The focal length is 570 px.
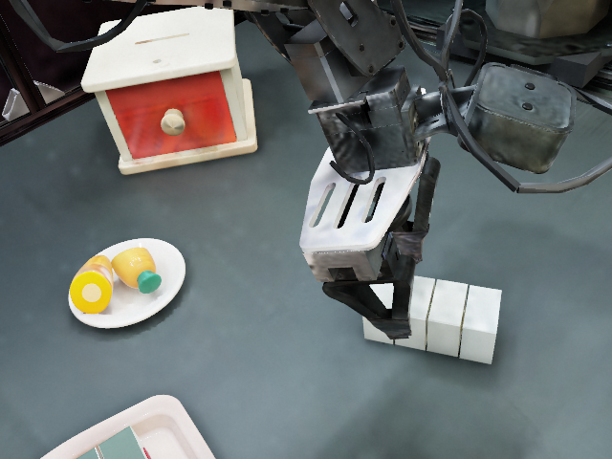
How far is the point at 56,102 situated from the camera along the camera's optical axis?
72.8 cm

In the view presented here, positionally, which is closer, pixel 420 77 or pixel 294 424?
pixel 294 424

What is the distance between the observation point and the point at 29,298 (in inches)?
19.75

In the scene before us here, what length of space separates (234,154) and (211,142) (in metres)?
0.03

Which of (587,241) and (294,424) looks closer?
(294,424)

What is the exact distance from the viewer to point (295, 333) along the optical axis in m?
0.44

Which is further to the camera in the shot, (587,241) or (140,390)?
(587,241)

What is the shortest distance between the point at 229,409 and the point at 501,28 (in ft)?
1.72

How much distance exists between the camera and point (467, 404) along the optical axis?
0.38 m

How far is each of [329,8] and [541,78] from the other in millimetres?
115

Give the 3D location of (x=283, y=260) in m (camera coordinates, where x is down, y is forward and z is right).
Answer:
(0.027, 0.497, -0.020)

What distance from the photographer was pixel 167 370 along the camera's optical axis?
1.403 feet

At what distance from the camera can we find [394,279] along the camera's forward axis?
30.9 centimetres

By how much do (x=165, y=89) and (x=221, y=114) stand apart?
0.06 meters

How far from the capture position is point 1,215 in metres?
0.60

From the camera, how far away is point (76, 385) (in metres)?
0.43

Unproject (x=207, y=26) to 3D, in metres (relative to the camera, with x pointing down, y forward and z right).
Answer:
(-0.217, 0.610, -0.105)
